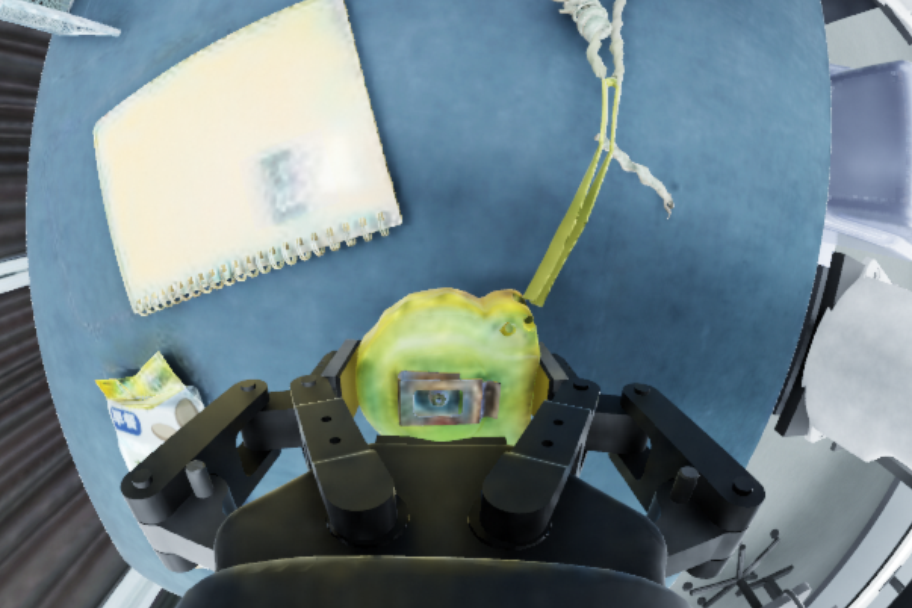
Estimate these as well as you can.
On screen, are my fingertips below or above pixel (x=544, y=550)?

In the picture, the fingertips are above pixel (x=544, y=550).

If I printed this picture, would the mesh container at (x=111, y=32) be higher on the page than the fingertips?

Yes.

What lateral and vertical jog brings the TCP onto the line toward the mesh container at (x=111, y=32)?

Correction is 24.8 cm left and 21.4 cm up.

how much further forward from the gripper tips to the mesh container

Approx. 5.5 cm.

